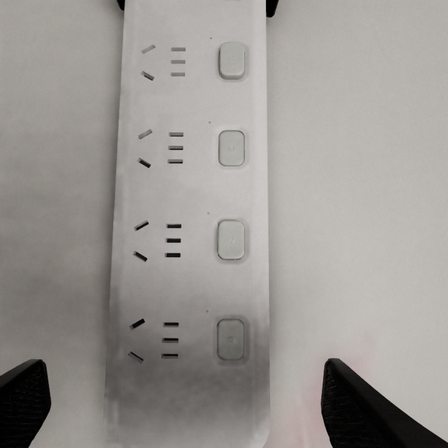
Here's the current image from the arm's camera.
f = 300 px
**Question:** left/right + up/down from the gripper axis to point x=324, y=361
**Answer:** It's 6.5 cm to the right and 2.1 cm down in the gripper's frame.

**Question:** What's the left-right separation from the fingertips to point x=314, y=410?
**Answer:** My estimate is 5.9 cm to the right.

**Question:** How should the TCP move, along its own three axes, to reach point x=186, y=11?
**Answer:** The TCP reaches point x=186, y=11 after a tool-frame translation of 0.4 cm to the left, 14.9 cm up and 6.7 cm forward.

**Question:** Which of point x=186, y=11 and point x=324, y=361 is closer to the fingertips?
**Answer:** Point x=324, y=361 sits closer.

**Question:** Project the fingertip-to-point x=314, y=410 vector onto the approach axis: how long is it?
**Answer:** Around 3.3 cm forward.

